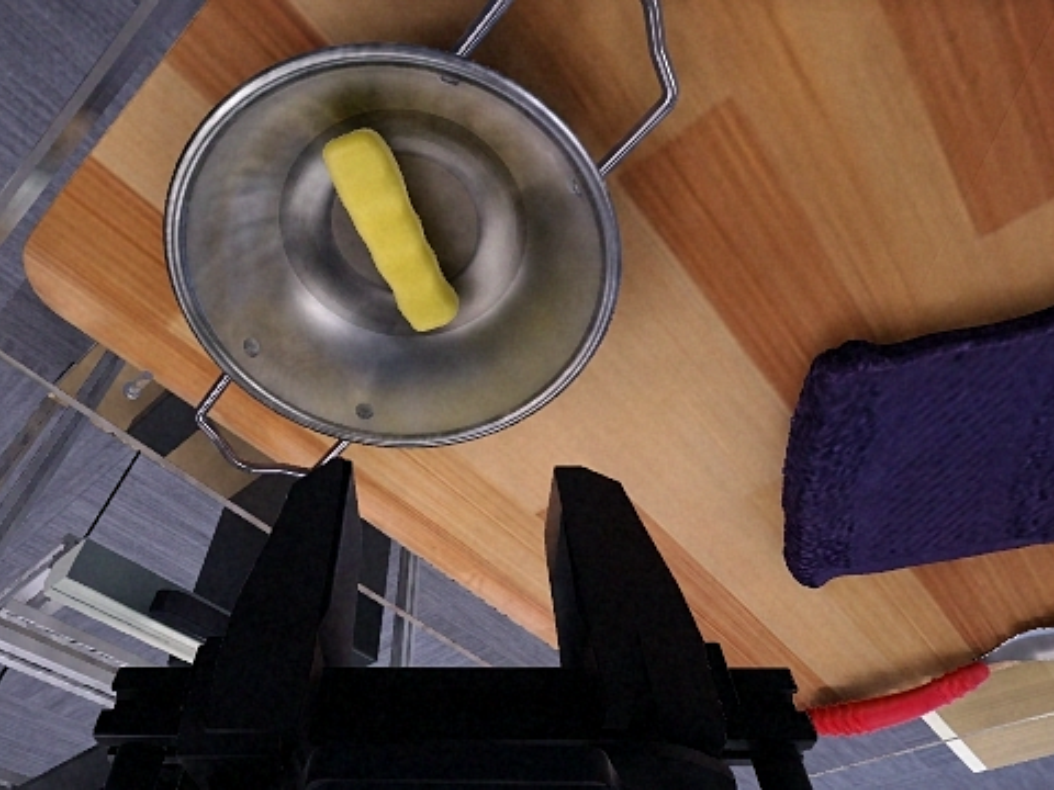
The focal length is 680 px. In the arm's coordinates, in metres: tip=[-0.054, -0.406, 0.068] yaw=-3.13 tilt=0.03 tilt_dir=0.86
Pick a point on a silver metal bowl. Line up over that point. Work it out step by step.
Silver metal bowl: pixel (328, 350)
Spot straight below the gripper: (461, 314)
Error right in the image ≈ -0.036 m
Error up in the image ≈ -0.007 m
Image right, in the arm's axes = (cos(yaw), sin(yaw)) = (cos(-3.13), sin(-3.13)) = (-1.000, -0.012)
Image up, in the arm's axes = (-sin(yaw), cos(yaw)) = (0.012, -1.000)
Move = error right × image right + error up × image up = -0.036 × (-1.000, -0.012) + (-0.007) × (0.012, -1.000) = (0.036, 0.007) m
Goal = tip + move = (-0.054, -0.406) + (0.036, 0.007) = (-0.018, -0.399) m
Length of the move = √(0.036² + 0.007²) = 0.037 m
Lined up to begin with (within 0.02 m)? 0.037 ≥ 0.02, so no
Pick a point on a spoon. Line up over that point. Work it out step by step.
Spoon: pixel (907, 705)
Spot straight below the gripper: (461, 314)
Error right in the image ≈ 0.199 m
Error up in the image ≈ -0.198 m
Image right, in the arm's axes = (cos(yaw), sin(yaw)) = (cos(-3.13), sin(-3.13)) = (-1.000, -0.012)
Image up, in the arm's axes = (-sin(yaw), cos(yaw)) = (0.012, -1.000)
Move = error right × image right + error up × image up = 0.199 × (-1.000, -0.012) + (-0.198) × (0.012, -1.000) = (-0.201, 0.196) m
Goal = tip + move = (-0.054, -0.406) + (-0.201, 0.196) = (-0.255, -0.210) m
Length of the move = √((-0.201)² + 0.196²) = 0.281 m
Lined up to begin with (within 0.02 m)? 0.281 ≥ 0.02, so no
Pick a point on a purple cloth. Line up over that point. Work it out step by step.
Purple cloth: pixel (969, 437)
Spot straight below the gripper: (461, 314)
Error right in the image ≈ 0.153 m
Error up in the image ≈ -0.039 m
Image right, in the arm's axes = (cos(yaw), sin(yaw)) = (cos(-3.13), sin(-3.13)) = (-1.000, -0.012)
Image up, in the arm's axes = (-sin(yaw), cos(yaw)) = (0.012, -1.000)
Move = error right × image right + error up × image up = 0.153 × (-1.000, -0.012) + (-0.039) × (0.012, -1.000) = (-0.153, 0.037) m
Goal = tip + move = (-0.054, -0.406) + (-0.153, 0.037) = (-0.207, -0.369) m
Length of the move = √((-0.153)² + 0.037²) = 0.157 m
Lined up to begin with (within 0.02 m)? 0.157 ≥ 0.02, so no
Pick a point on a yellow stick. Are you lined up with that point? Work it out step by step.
Yellow stick: pixel (361, 187)
Spot straight below the gripper: (461, 314)
Error right in the image ≈ -0.023 m
Error up in the image ≈ 0.041 m
Image right, in the arm's axes = (cos(yaw), sin(yaw)) = (cos(-3.13), sin(-3.13)) = (-1.000, -0.012)
Image up, in the arm's axes = (-sin(yaw), cos(yaw)) = (0.012, -1.000)
Move = error right × image right + error up × image up = -0.023 × (-1.000, -0.012) + 0.041 × (0.012, -1.000) = (0.023, -0.041) m
Goal = tip + move = (-0.054, -0.406) + (0.023, -0.041) = (-0.031, -0.447) m
Length of the move = √(0.023² + (-0.041)²) = 0.047 m
Lined up (within 0.02 m)? 0.047 ≥ 0.02, so no
